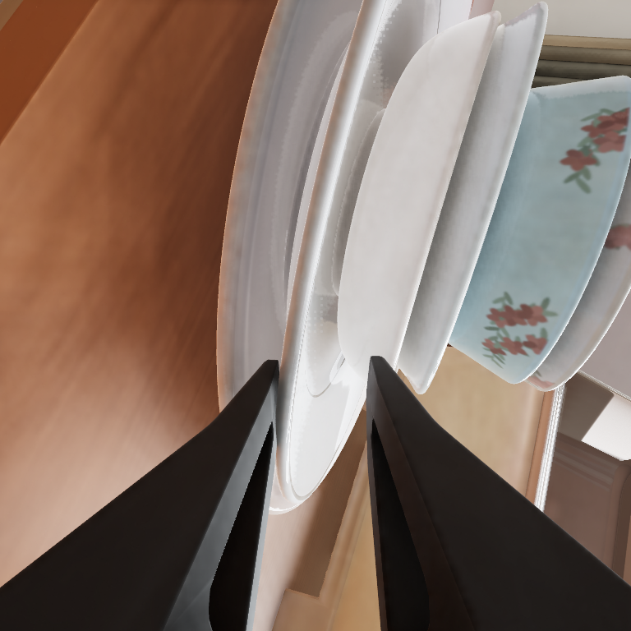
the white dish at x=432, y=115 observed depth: 13 centimeters
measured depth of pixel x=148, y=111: 11 centimeters
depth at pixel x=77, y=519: 12 centimeters
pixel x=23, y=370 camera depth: 9 centimeters
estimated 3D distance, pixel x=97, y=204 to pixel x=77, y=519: 8 centimeters
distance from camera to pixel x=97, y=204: 10 centimeters
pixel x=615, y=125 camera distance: 13 centimeters
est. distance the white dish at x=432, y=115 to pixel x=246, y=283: 7 centimeters
